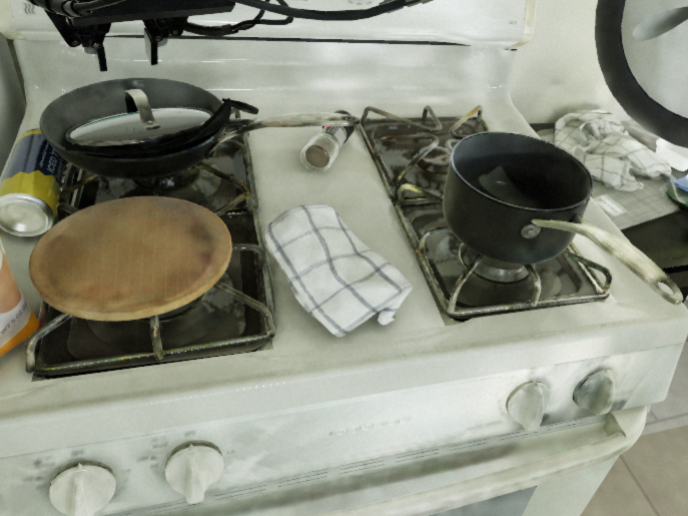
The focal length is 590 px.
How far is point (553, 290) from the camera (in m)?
0.733
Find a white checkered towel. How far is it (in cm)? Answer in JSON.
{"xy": [354, 288], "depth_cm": 59.6}
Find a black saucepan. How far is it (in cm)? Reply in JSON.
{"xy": [535, 216], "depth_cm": 61.5}
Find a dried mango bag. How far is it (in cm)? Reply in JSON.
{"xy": [2, 314], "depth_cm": 50.4}
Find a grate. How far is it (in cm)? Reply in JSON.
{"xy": [606, 287], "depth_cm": 69.7}
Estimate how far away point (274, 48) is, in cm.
91.4
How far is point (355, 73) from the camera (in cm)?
96.8
